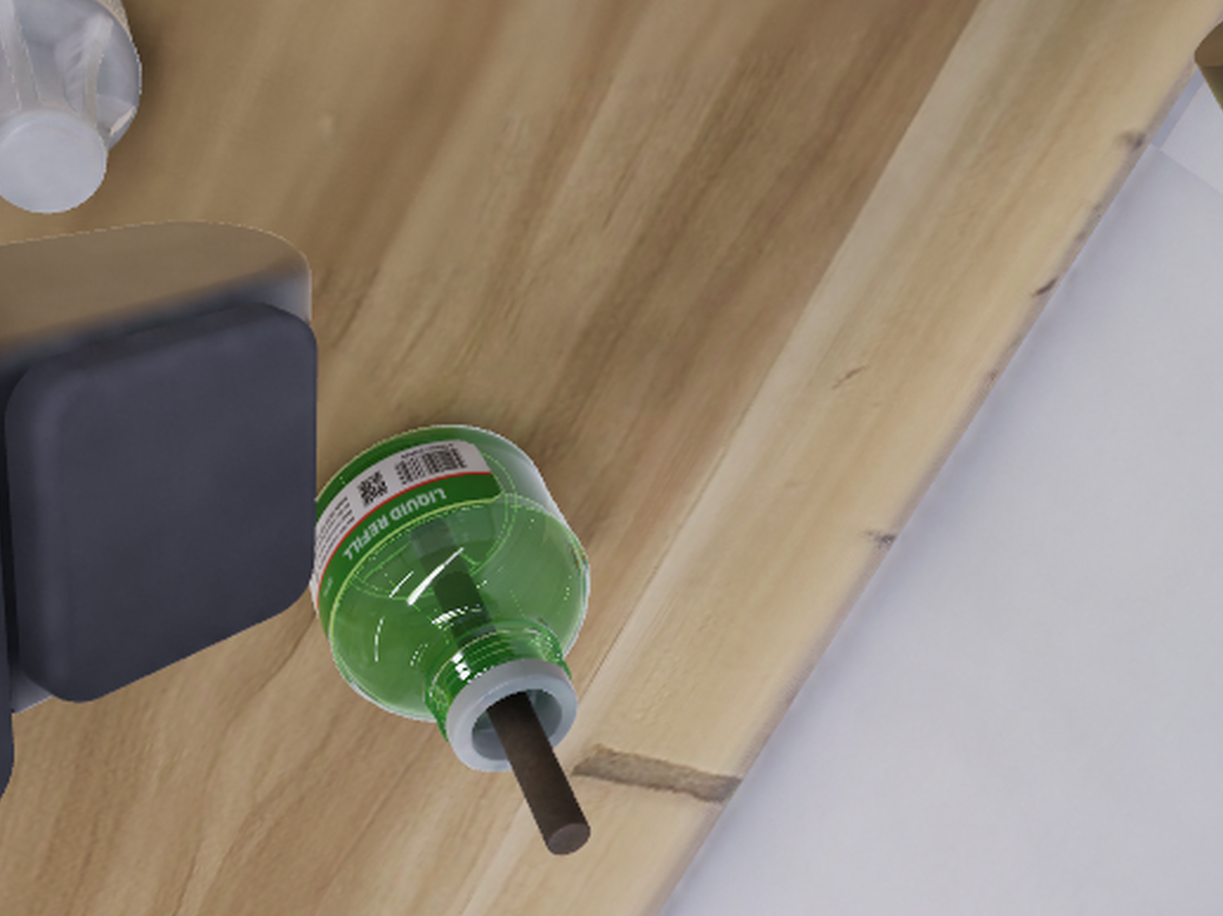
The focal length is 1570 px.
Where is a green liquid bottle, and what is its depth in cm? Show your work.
Pixel: (419, 551)
Edge pixels: (330, 639), (575, 639)
Apparent size = 575 − 330 = 245 px
Real size ≈ 4.1 cm
Distance from the camera = focal length × real size ÷ apparent size = 1570 × 4.1 ÷ 245 = 26.3 cm
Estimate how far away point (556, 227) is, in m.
0.265
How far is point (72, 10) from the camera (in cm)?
19.6
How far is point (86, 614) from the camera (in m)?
0.081
